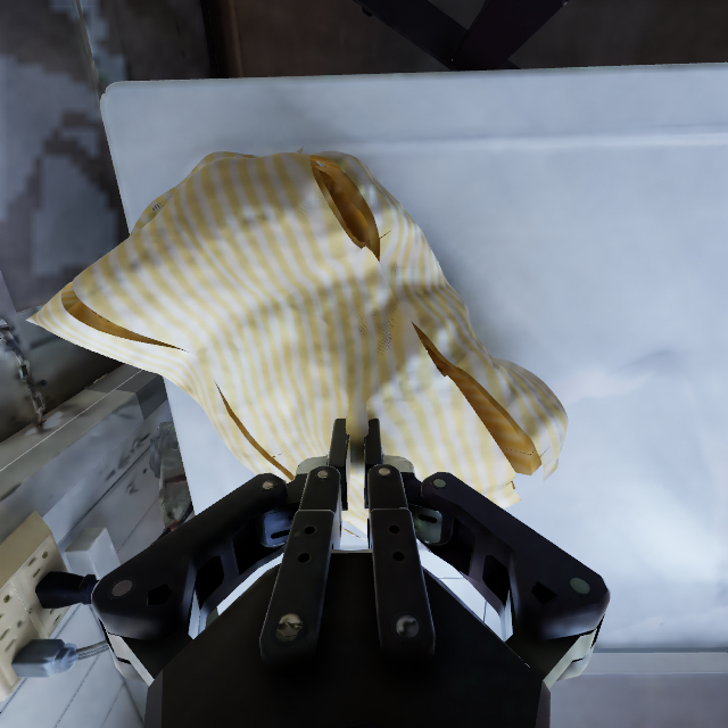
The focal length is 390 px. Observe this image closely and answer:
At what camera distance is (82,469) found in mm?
417

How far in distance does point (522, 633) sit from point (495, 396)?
0.123 m

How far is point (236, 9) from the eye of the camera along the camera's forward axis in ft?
3.029

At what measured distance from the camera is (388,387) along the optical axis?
0.182 metres

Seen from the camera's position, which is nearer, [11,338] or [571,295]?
[571,295]

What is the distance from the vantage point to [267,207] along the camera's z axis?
168 millimetres

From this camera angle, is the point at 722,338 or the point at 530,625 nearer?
the point at 530,625

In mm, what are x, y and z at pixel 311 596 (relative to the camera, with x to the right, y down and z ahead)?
(-12, 54, 91)

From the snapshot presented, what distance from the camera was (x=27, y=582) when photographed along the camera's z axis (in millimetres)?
310

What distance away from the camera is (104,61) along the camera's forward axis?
56.5 cm

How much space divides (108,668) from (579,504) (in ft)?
1.992

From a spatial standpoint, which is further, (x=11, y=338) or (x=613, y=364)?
(x=11, y=338)

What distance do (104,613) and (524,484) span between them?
0.317m

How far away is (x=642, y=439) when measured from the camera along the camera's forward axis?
0.318m

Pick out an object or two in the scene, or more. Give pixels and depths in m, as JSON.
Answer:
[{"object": "door chain", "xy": [13, 344], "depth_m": 0.398}, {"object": "black power plug", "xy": [57, 587], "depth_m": 0.319}]

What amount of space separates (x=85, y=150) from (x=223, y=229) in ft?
1.741

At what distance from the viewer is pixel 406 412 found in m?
0.188

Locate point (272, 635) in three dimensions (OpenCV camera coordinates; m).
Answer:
(-0.019, 0.057, 0.083)
